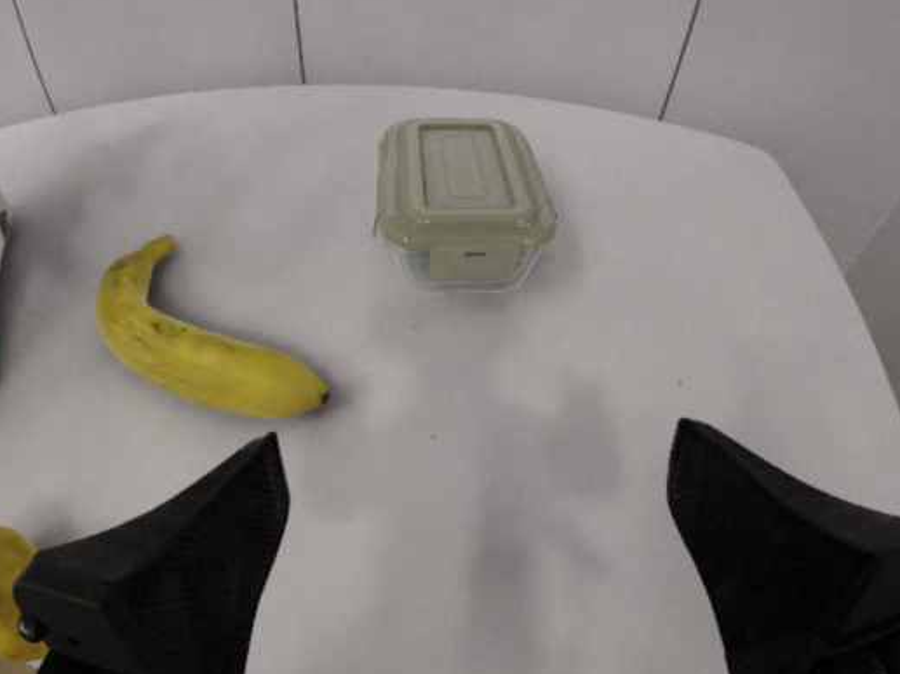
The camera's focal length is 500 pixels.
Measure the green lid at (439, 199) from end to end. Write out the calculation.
True span ≈ 10.5 cm
Edge pixels: (374, 199), (551, 199)
Span in pixels = 551 − 374 = 177 px
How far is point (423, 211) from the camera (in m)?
0.258
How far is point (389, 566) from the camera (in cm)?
21.4
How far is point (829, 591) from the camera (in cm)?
5.4
